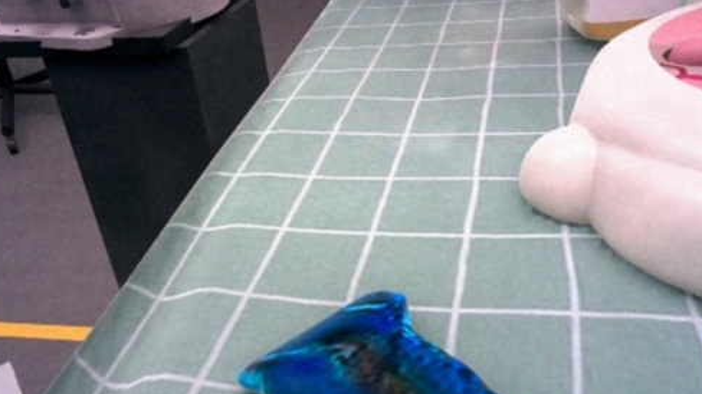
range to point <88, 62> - 61.3 cm
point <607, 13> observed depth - 45.4 cm
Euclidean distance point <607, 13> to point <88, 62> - 40.4 cm
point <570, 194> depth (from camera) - 29.5 cm
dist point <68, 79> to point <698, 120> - 51.8 cm
